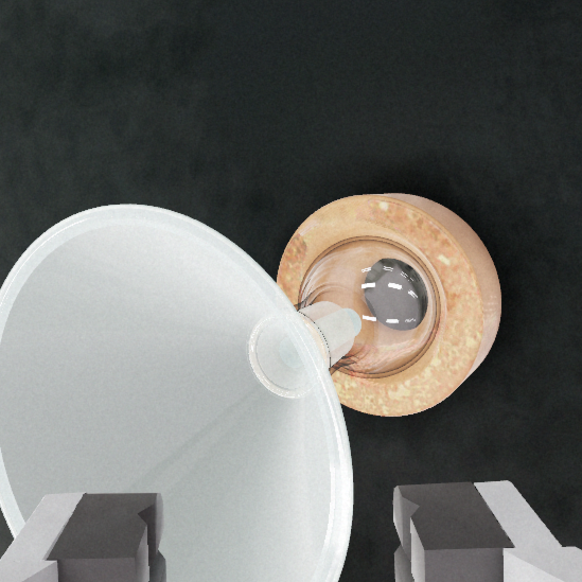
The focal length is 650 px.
Measure how far the round bottom flask at x=382, y=316 is from the gripper's fingertips.
Options: 5 in | 3 in | 9 in
5 in
The point at x=401, y=447, left of the hand or right of it?
Options: right | left
right
how far do I still have to push forward to be even with the point at x=401, y=447
Options: 7 in | 12 in
7 in
